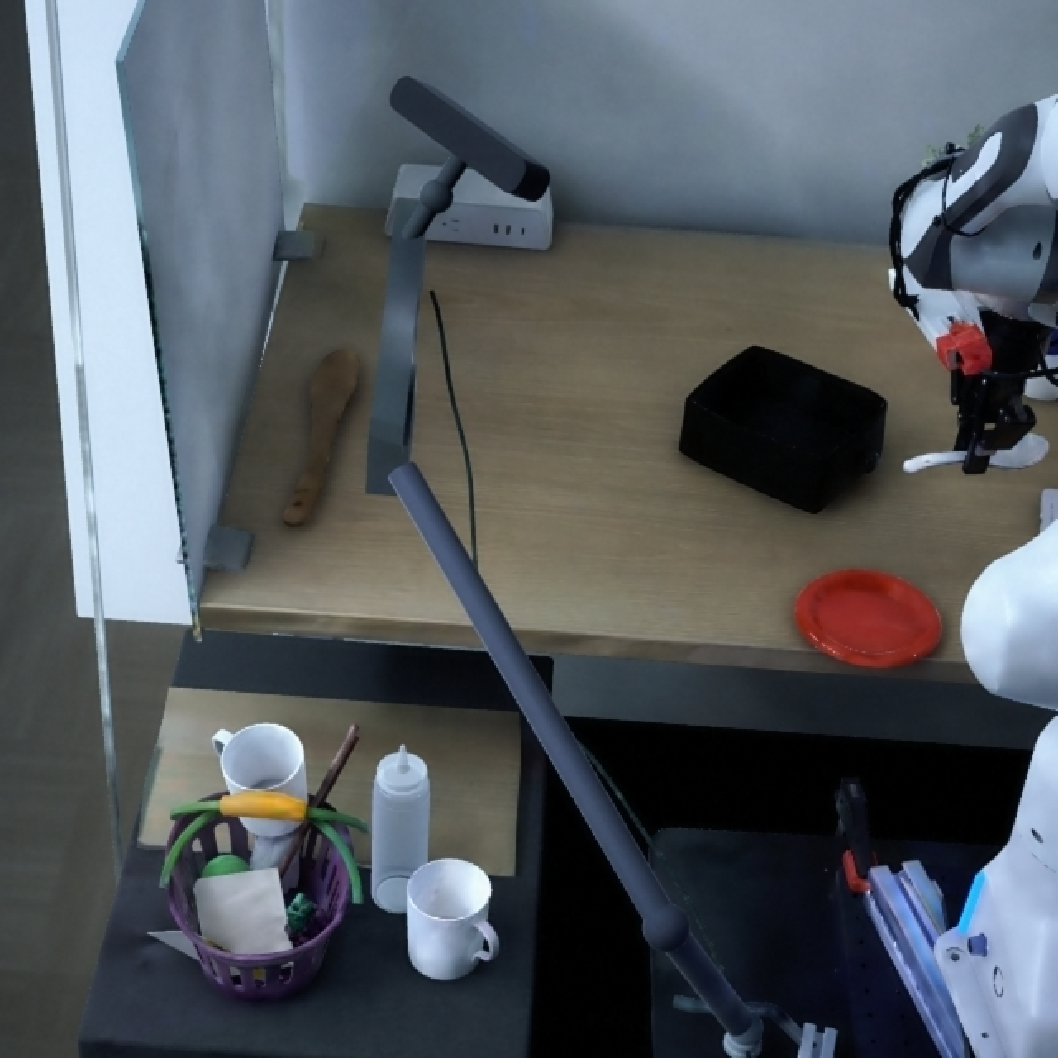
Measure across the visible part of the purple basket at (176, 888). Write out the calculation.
Physical span ≈ 19.0 cm
Edges: (247, 1001), (272, 791)
Span in pixels = √((272 − 247)² + (1001 − 791)²) = 211 px
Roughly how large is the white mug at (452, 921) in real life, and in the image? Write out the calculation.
Physical span ≈ 10.5 cm
Edges: (450, 859), (455, 978)
Span in pixels = √((455 − 450)² + (978 − 859)²) = 119 px
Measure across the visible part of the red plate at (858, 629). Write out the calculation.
Physical span ≈ 13.5 cm
Edges: (795, 609), (941, 627)
Span in pixels = √((941 − 795)² + (627 − 609)²) = 147 px
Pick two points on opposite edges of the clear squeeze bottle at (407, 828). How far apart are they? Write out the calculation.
Physical span ≈ 5.0 cm
Edges: (372, 828), (428, 828)
Span in pixels = 428 − 372 = 56 px
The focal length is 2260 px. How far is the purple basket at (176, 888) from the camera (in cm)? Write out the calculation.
Distance from the camera = focal length × physical span ÷ span in pixels = 2260 × 19.0 ÷ 211 = 203.5 cm
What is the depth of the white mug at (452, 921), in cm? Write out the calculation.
Distance from the camera = focal length × physical span ÷ span in pixels = 2260 × 10.5 ÷ 119 = 199.4 cm
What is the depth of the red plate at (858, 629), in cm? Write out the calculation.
Distance from the camera = focal length × physical span ÷ span in pixels = 2260 × 13.5 ÷ 147 = 207.6 cm
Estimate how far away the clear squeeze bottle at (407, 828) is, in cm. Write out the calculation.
Distance from the camera = focal length × physical span ÷ span in pixels = 2260 × 5.0 ÷ 56 = 201.8 cm
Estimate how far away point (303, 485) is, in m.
2.195
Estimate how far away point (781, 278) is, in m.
2.567
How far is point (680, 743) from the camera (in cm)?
312.3
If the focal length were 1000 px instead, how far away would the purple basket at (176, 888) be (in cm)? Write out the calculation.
Distance from the camera = focal length × physical span ÷ span in pixels = 1000 × 19.0 ÷ 211 = 90.0 cm
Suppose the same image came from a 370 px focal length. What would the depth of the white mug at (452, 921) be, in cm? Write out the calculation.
Distance from the camera = focal length × physical span ÷ span in pixels = 370 × 10.5 ÷ 119 = 32.6 cm
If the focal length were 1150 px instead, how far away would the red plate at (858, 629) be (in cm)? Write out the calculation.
Distance from the camera = focal length × physical span ÷ span in pixels = 1150 × 13.5 ÷ 147 = 105.6 cm
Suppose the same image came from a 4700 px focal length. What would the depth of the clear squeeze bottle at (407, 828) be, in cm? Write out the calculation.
Distance from the camera = focal length × physical span ÷ span in pixels = 4700 × 5.0 ÷ 56 = 419.6 cm
